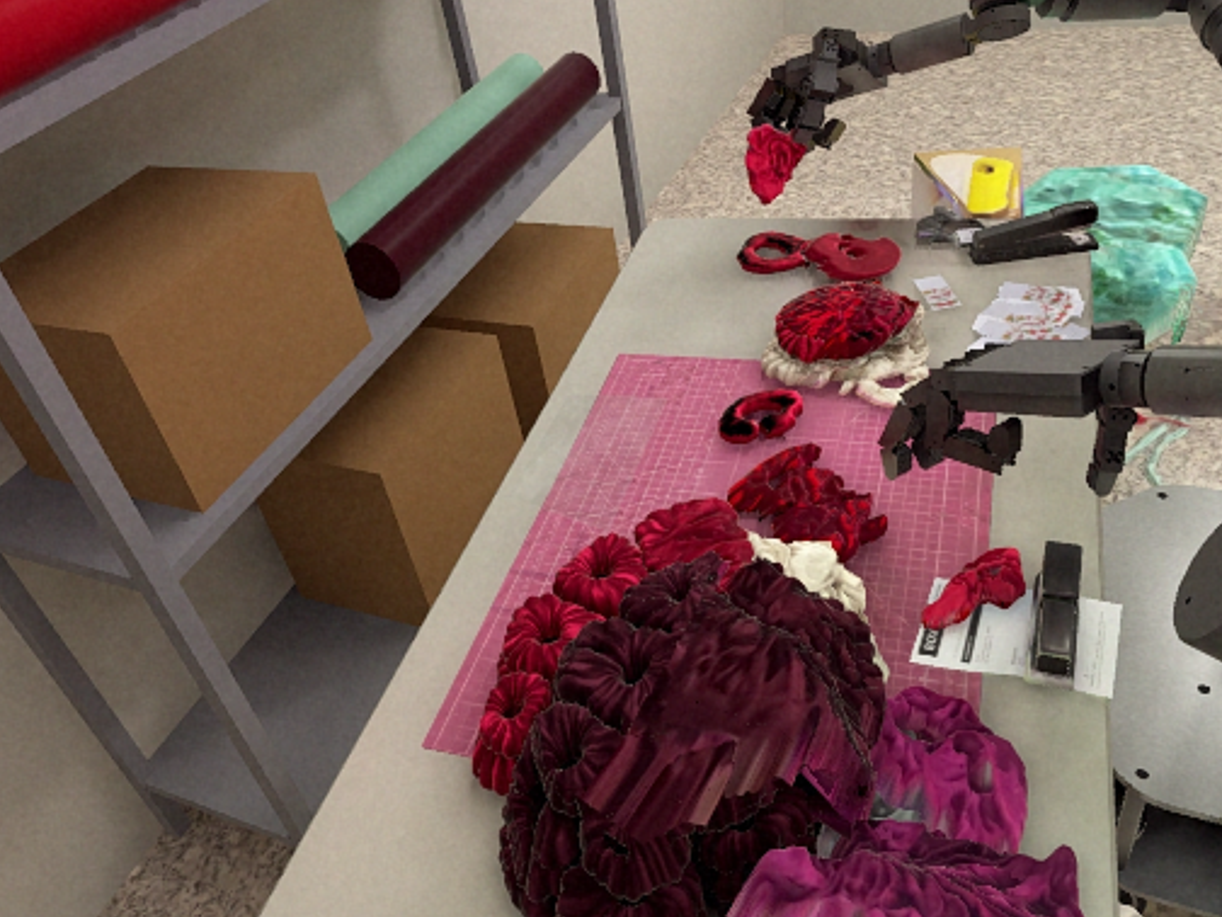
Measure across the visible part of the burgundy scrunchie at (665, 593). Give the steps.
Actual size ≈ 8.9 cm
Edges: (633, 585), (744, 599)
Apparent size = √((744 − 633)² + (599 − 585)²) = 112 px
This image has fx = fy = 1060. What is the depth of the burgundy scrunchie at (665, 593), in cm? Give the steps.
Distance = focal length × actual size ÷ apparent size = 1060 × 8.9 ÷ 112 = 84.2 cm
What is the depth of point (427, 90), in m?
2.157
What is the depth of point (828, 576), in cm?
94.5
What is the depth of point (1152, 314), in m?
1.857
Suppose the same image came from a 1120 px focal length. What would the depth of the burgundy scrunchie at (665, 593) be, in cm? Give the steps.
Distance = focal length × actual size ÷ apparent size = 1120 × 8.9 ÷ 112 = 89.0 cm
